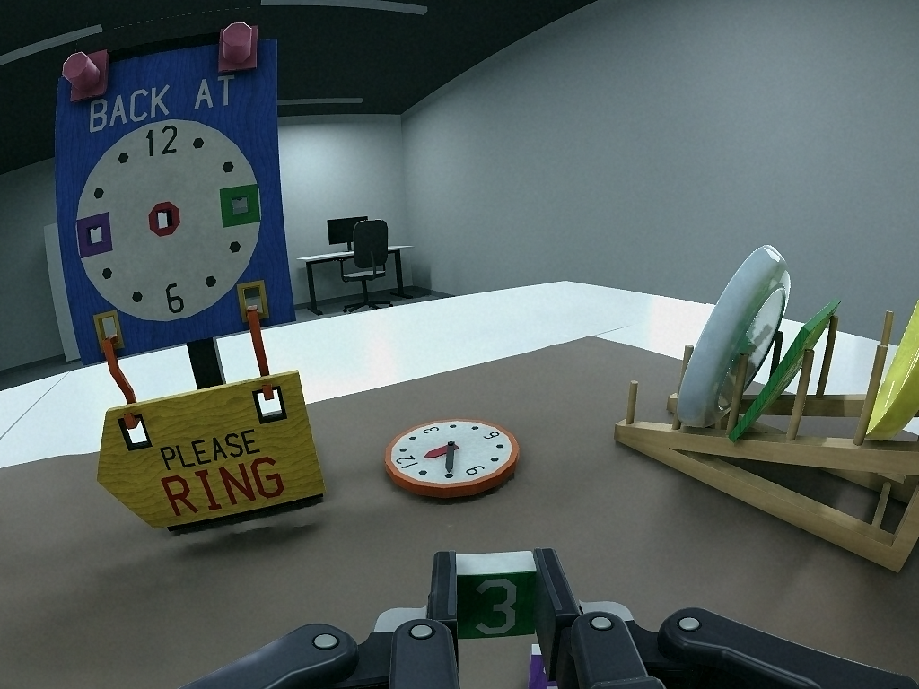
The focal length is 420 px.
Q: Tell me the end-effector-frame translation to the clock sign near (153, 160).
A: Left: 20.8 cm, then up: 18.9 cm, then forward: 8.8 cm.
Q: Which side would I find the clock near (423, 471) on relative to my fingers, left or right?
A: Left.
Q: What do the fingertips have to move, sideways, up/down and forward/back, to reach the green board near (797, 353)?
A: Right: 22.0 cm, then up: 6.4 cm, then forward: 10.8 cm.
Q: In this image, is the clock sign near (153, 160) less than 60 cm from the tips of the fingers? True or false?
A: True.
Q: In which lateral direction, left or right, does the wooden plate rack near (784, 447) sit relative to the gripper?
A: Right.
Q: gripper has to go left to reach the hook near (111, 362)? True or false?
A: True.
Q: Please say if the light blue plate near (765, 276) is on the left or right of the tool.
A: Right.
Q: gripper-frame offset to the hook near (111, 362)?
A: Left: 24.1 cm, then up: 5.8 cm, then forward: 9.8 cm.
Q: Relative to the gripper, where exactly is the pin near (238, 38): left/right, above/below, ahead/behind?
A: Left: 14.2 cm, then up: 25.3 cm, then forward: 6.5 cm.
